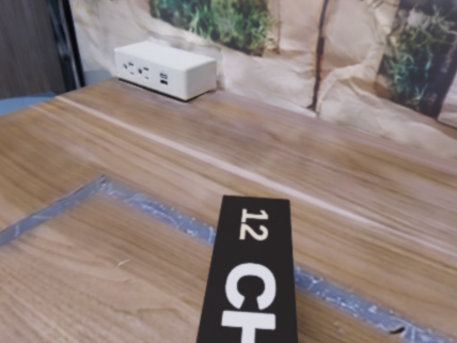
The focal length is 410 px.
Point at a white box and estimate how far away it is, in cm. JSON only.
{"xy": [147, 61], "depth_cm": 57.5}
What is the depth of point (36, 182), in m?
0.403
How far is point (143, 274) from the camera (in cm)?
31.2
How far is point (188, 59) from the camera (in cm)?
58.3
